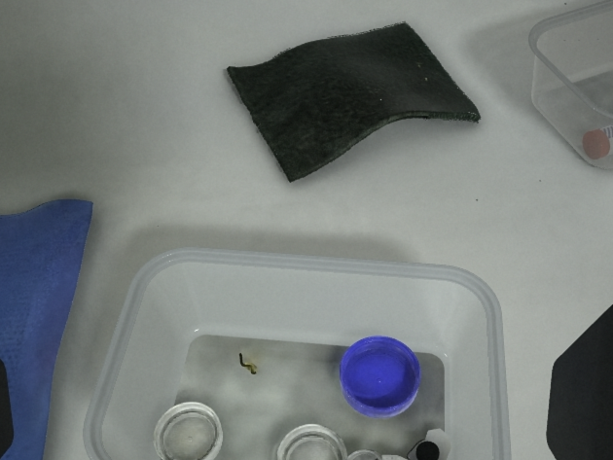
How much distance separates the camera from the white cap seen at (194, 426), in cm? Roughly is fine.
33 cm.
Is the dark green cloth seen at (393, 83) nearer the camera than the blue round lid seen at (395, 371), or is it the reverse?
The blue round lid.
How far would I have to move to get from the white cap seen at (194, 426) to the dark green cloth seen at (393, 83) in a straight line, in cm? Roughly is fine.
26 cm.
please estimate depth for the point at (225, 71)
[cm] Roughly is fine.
51 cm.
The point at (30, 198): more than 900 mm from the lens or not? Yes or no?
No.
